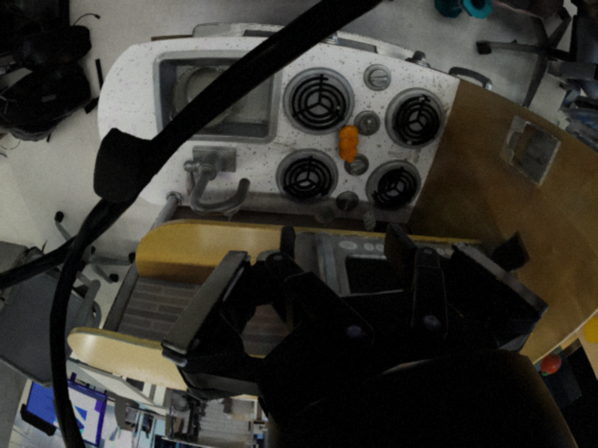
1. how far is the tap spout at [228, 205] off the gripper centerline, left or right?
left by 12.5 centimeters
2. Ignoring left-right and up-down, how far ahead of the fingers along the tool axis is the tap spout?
about 21.5 centimeters
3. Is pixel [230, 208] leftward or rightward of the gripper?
left
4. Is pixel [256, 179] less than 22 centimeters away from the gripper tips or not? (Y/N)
N
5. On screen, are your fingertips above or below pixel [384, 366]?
above
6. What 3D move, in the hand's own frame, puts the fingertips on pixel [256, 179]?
left by 10.8 centimeters, down by 6.0 centimeters, forward by 41.2 centimeters
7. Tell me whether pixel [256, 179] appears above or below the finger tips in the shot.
above
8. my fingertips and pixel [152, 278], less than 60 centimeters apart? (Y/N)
Y
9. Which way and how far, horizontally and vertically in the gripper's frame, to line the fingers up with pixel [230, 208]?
left by 12.2 centimeters, down by 5.7 centimeters
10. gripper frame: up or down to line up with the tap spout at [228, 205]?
down
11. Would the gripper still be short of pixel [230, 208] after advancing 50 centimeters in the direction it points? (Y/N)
N
